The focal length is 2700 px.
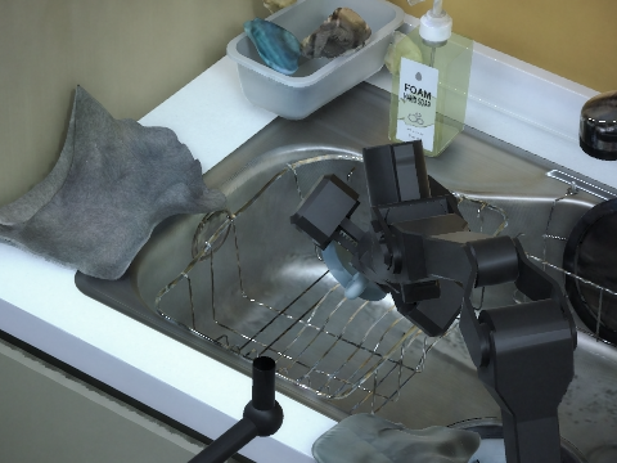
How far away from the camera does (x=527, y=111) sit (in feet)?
9.98

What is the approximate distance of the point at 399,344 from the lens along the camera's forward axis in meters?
2.75

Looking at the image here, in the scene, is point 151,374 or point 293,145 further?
point 293,145

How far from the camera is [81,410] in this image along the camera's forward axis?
2.81 meters

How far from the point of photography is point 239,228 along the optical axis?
3007mm

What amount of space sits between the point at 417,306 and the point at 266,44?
513 millimetres

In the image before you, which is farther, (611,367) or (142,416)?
(611,367)

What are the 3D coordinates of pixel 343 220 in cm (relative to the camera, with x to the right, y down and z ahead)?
(3.4, -1.0, 259.1)

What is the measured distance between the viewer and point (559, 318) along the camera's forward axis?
2.19 meters

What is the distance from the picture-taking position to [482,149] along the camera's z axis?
300.7 centimetres

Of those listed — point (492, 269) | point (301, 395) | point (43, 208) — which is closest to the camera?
point (492, 269)

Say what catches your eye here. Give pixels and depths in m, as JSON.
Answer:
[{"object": "wire sink rack", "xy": [234, 216], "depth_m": 2.894}, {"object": "soap dispenser bottle", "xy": [436, 91], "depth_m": 2.927}, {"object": "grey cloth", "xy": [99, 165], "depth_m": 2.885}]

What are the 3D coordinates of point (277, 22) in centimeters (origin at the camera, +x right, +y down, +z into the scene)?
(-3.6, -23.7, 306.8)

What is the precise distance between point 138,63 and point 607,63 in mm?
518

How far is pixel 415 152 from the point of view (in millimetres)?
2492

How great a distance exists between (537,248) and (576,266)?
0.05 metres

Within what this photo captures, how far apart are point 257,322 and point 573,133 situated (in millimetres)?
413

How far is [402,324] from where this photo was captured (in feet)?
9.99
